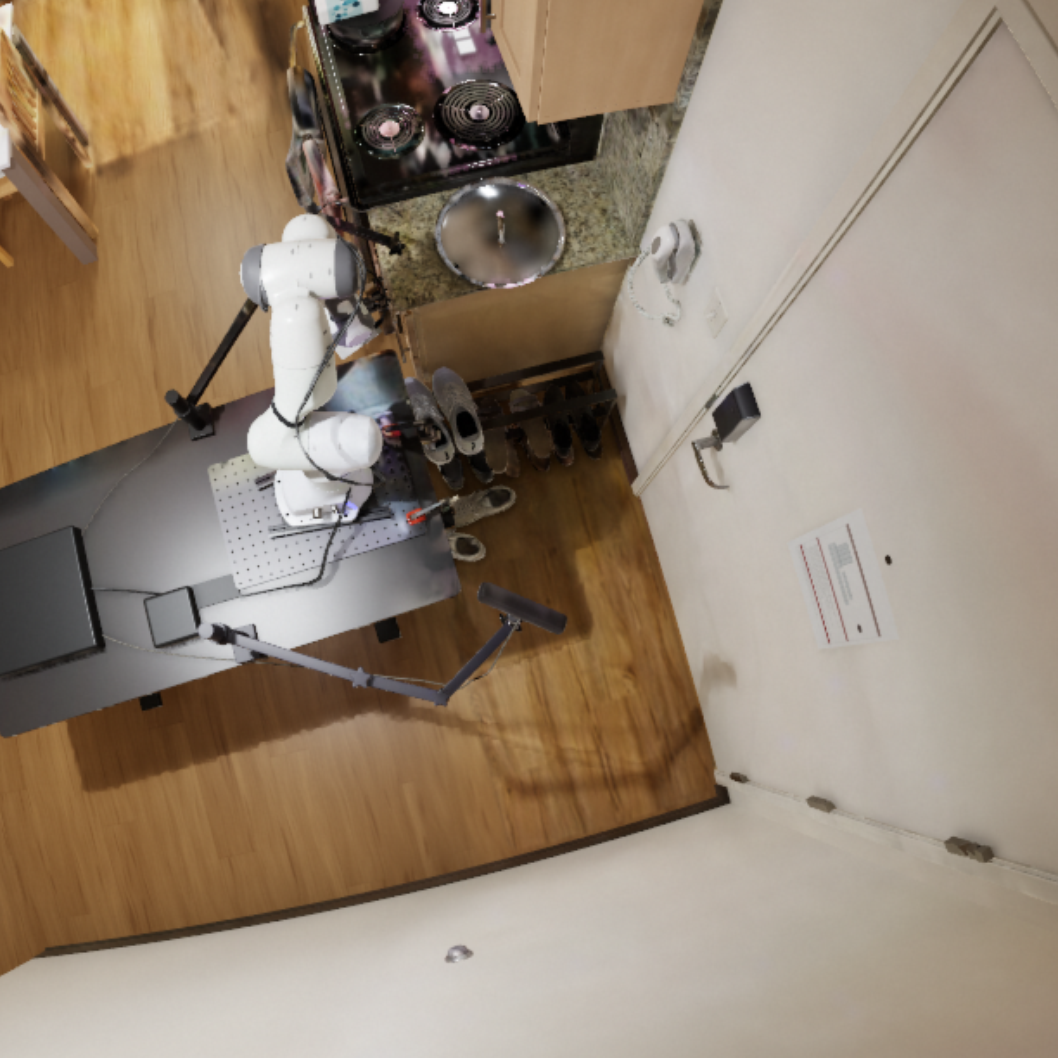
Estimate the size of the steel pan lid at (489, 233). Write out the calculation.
Real size ≈ 31.7 cm
Edge pixels: (433, 233), (564, 233)
Size in the image = 564 - 433 = 131 px
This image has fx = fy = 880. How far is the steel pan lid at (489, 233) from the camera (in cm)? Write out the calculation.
Distance = focal length · real size / size in the image = 880 · 31.7 / 131 = 212.9 cm
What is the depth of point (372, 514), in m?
1.971
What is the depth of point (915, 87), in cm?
82.1
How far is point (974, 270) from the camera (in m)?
0.853
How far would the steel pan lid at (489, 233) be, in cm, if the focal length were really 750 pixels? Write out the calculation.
Distance = focal length · real size / size in the image = 750 · 31.7 / 131 = 181.5 cm
